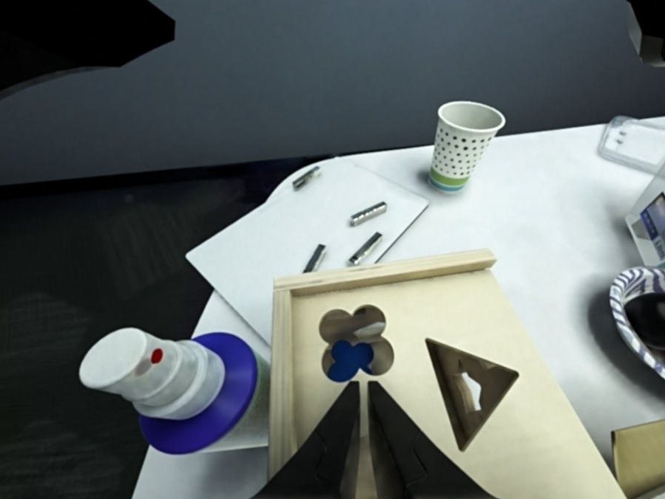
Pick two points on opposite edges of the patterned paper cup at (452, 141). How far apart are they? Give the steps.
Physical size: about 7.6 cm
Edge pixels: (436, 131), (479, 159)
Size in pixels = sqrt((479 - 436)^2 + (159 - 131)^2) = 51 px
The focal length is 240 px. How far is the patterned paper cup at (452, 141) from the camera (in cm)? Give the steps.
Depth = focal length * physical size / size in pixels = 240 * 7.6 / 51 = 35.8 cm
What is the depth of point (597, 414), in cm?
22.2
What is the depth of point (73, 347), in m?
0.99
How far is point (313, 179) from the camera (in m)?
0.42
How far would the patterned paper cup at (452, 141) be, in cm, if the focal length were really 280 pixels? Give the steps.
Depth = focal length * physical size / size in pixels = 280 * 7.6 / 51 = 41.7 cm
